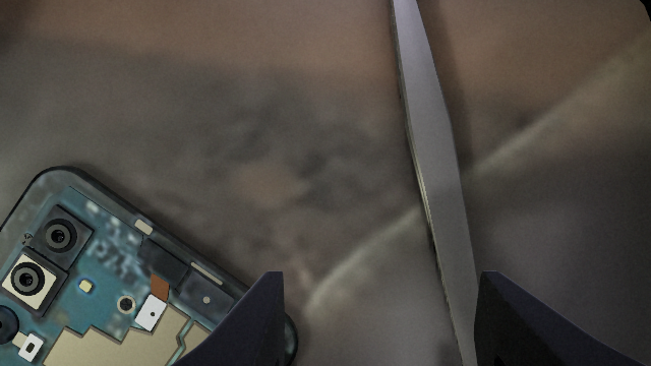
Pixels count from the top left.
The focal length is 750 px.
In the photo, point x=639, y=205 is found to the right of the gripper.
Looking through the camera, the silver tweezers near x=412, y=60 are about 165 mm away.
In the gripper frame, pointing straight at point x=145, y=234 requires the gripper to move down.
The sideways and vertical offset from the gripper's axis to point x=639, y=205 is 64 mm to the right and 11 mm down.
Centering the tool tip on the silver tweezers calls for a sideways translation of 10 mm to the right.
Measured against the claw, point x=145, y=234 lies left.
